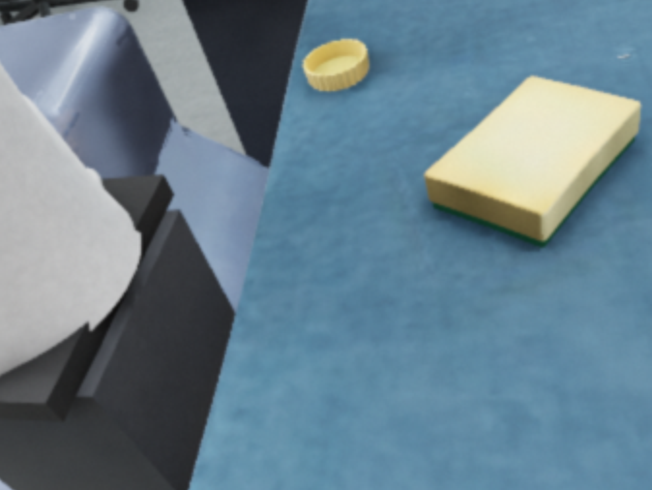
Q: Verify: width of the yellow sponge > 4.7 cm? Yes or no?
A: Yes
